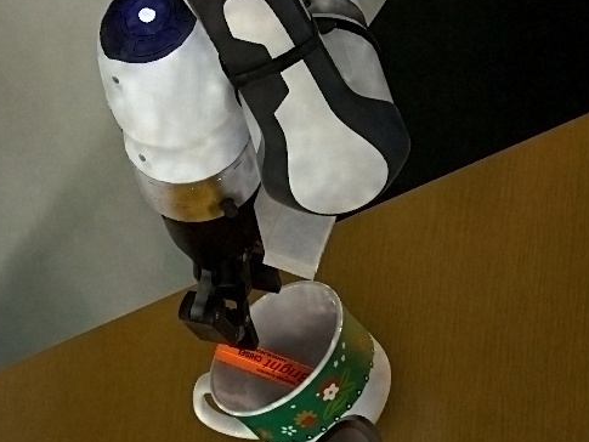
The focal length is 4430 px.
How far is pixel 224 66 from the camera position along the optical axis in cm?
280.9

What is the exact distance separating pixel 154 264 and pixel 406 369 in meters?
0.84

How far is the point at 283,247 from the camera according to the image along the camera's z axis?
9.772 feet

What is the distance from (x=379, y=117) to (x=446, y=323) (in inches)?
16.99

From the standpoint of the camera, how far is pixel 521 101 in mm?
3914

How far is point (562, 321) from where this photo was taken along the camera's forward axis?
3.18 meters

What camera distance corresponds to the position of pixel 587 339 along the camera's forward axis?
3.16 m

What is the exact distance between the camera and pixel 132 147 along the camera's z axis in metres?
2.97

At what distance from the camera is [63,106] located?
4.03 metres

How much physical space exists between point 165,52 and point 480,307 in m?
0.47

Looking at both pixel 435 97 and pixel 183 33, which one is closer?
pixel 183 33

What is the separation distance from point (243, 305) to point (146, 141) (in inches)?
8.49

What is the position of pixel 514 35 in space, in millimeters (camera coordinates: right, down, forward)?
(196, -165, 3961)

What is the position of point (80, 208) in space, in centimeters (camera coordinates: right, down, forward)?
(-19.3, -1.1, 399.3)

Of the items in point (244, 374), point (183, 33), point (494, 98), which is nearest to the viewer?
point (183, 33)

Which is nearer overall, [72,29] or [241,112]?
[241,112]

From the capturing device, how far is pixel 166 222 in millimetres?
3048

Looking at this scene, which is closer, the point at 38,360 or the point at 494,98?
the point at 38,360

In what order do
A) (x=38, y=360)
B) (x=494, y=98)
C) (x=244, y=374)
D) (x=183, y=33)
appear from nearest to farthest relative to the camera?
(x=183, y=33) < (x=244, y=374) < (x=38, y=360) < (x=494, y=98)

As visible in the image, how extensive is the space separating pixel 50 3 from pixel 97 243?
24.2cm

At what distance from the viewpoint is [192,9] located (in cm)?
277.2

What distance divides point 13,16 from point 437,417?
0.95 m

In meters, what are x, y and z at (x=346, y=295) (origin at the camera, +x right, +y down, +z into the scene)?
(0.040, 0.057, 3.357)
